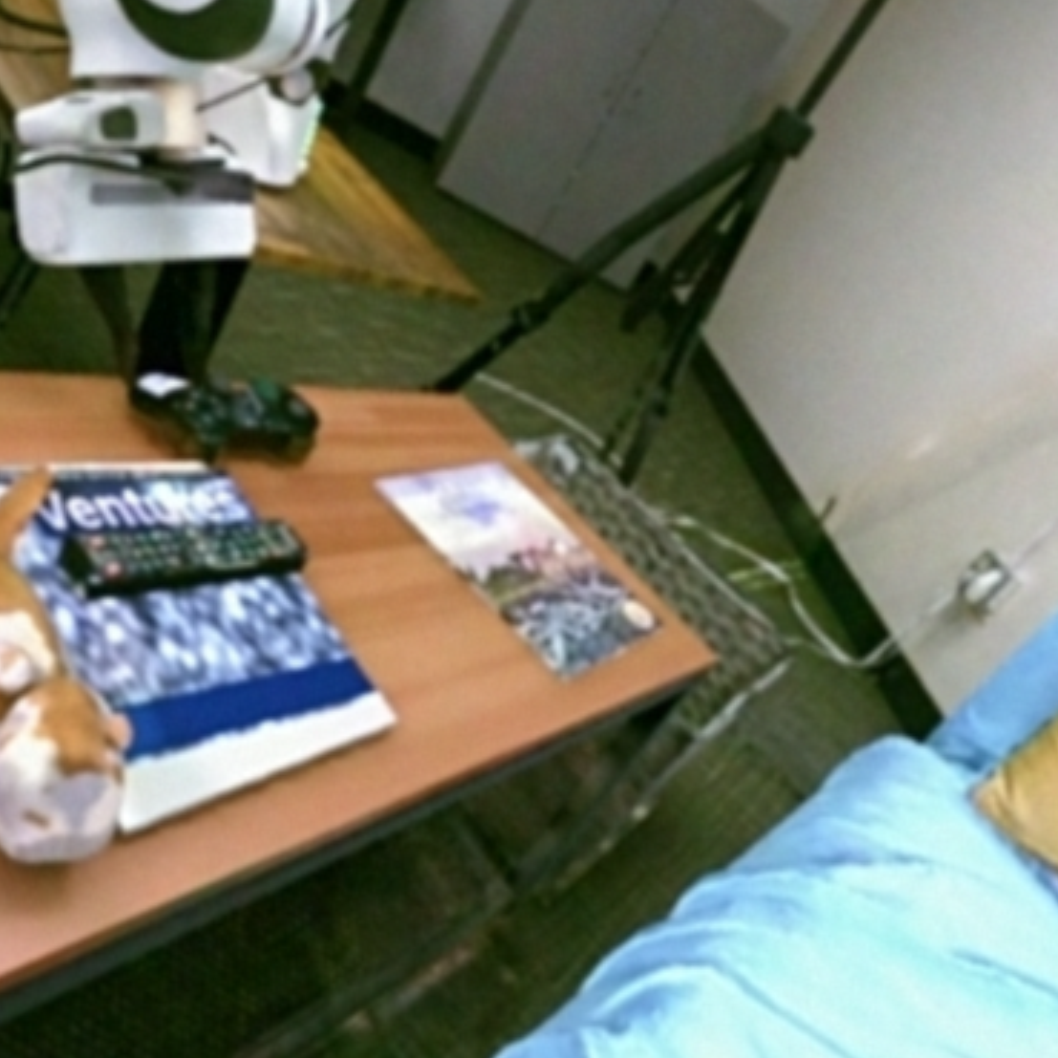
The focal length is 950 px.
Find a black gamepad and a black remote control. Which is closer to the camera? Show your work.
Black gamepad: at (250, 417), depth ≈ 78.5 cm
Black remote control: at (213, 546), depth ≈ 64.4 cm
Depths: 64.4 < 78.5
Closer to the camera: black remote control
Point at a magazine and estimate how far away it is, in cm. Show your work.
Location: (474, 534)
Edges: (434, 473), (614, 653)
Span in the image = √((614 − 434)² + (653 − 473)²) = 255 px
Real span ≈ 25.7 cm
Distance from the camera = focal length × real span ÷ span in the image = 950 × 25.7 ÷ 255 = 95.7 cm
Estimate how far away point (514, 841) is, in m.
1.25
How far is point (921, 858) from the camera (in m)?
0.94
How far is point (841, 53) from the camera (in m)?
1.52
